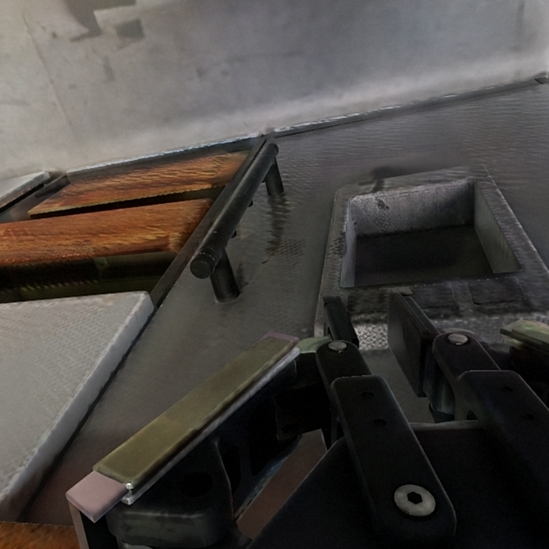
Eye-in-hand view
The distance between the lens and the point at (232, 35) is 56.5 centimeters.
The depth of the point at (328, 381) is 10.8 centimeters.
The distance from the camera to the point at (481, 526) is 7.0 centimeters.
